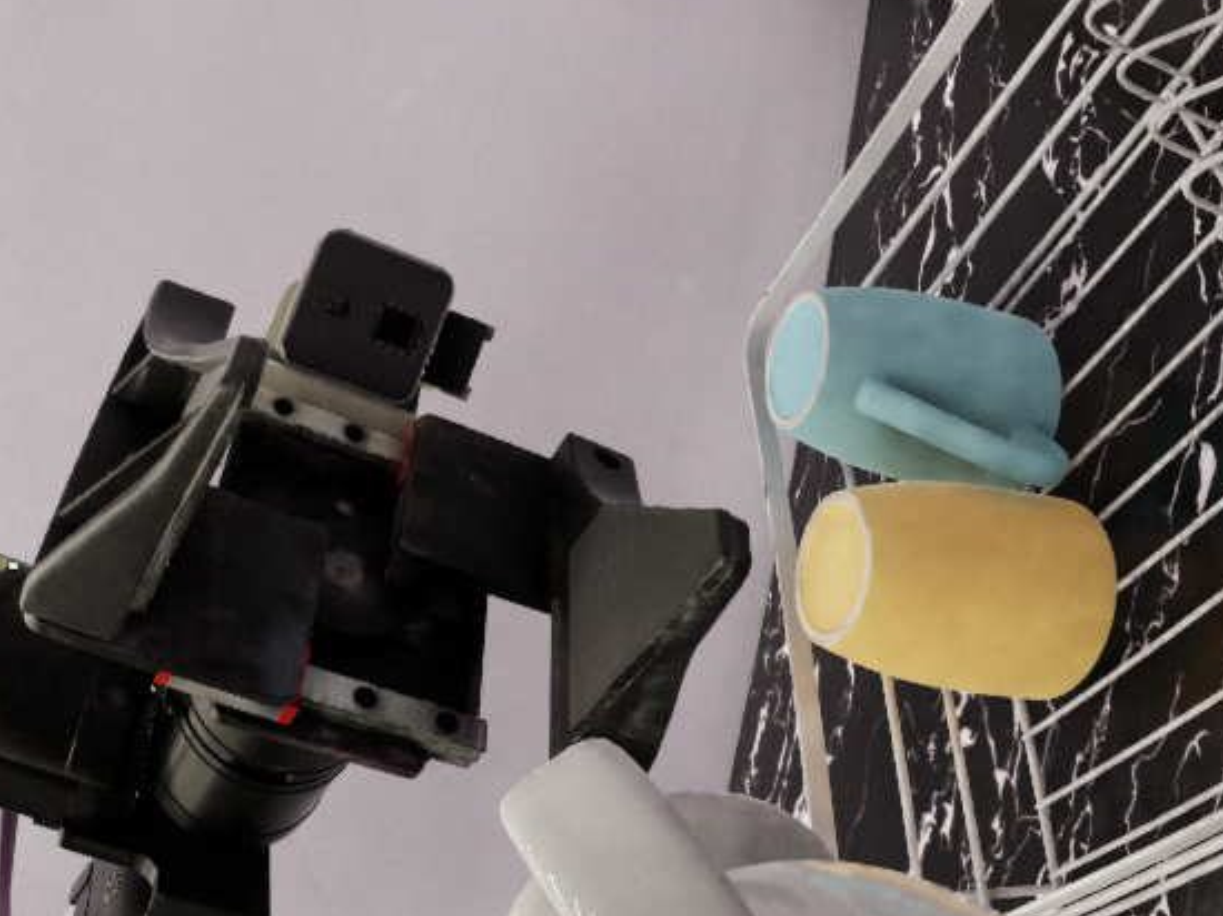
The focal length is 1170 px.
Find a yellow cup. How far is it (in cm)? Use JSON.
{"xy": [957, 599], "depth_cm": 38.6}
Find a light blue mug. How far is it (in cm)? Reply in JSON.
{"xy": [886, 356], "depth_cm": 43.1}
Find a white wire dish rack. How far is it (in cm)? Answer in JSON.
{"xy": [890, 127], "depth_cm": 43.8}
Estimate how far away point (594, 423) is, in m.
0.76
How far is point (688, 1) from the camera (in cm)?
73.3
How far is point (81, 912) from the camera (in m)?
0.36
